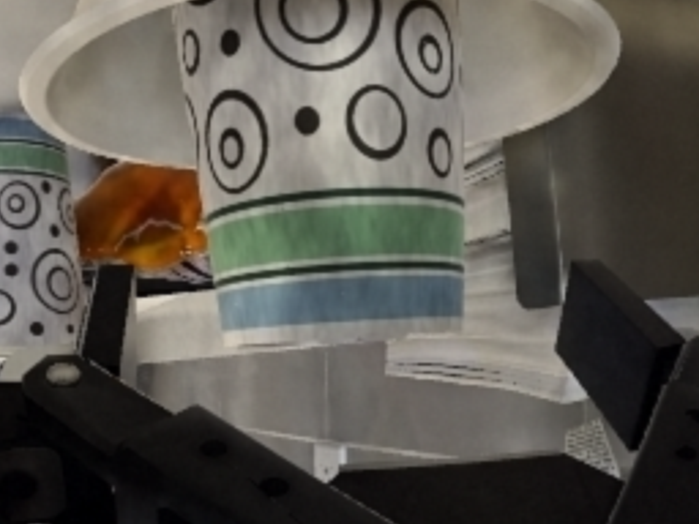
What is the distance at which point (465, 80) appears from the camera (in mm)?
263

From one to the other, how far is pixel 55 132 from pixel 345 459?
2.112 feet

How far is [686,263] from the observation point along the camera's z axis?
0.900ft

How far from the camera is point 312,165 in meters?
0.179

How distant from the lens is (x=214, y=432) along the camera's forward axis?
0.092 m

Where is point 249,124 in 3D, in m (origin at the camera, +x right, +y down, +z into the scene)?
(-0.022, -0.030, 0.183)

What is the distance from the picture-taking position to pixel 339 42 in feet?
0.587

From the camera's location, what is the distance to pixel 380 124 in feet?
0.594

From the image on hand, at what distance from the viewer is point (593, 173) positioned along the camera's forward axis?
261mm

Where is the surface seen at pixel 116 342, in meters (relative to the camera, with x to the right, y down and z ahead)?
(-0.035, 0.012, 0.123)

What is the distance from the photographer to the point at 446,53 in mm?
195

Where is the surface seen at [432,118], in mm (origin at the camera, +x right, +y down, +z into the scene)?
(19, -32, 189)

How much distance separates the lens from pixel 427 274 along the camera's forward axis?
187 mm

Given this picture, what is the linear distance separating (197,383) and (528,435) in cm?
85.6

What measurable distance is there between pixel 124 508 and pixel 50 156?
12.40 inches
